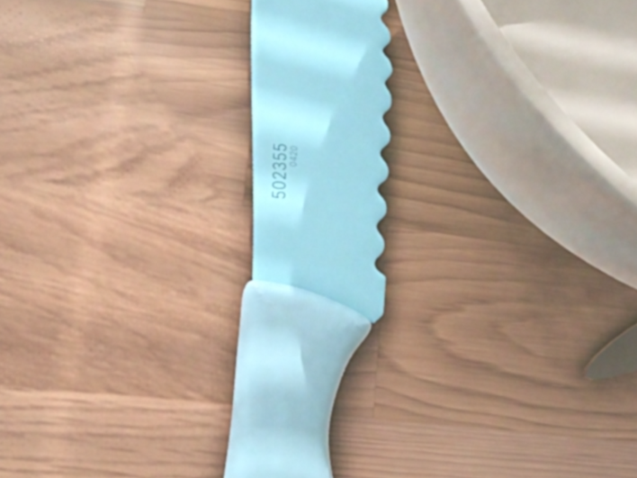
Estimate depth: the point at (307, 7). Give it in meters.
Depth: 0.180 m.
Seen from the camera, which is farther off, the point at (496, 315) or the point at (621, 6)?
Probably the point at (621, 6).
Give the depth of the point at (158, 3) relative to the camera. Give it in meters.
Its depth is about 0.182 m.
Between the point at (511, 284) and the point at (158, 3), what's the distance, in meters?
They're about 0.125 m apart.
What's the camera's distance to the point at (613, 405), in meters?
It's roughly 0.168 m from the lens.
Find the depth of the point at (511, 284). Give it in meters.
Looks like 0.174 m.
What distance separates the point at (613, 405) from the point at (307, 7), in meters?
Approximately 0.137 m.
